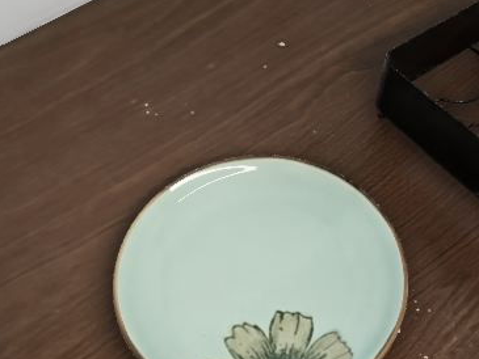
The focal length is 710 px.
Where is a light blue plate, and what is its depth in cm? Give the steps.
Location: (235, 271)
Edge pixels: (113, 286), (407, 286)
Apparent size = 407 − 113 = 294 px
Physical size ≈ 20.0 cm
Depth = focal length × physical size ÷ apparent size = 710 × 20.0 ÷ 294 = 48.3 cm
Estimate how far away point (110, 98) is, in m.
0.60
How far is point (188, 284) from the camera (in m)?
0.50
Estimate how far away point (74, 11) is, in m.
0.67
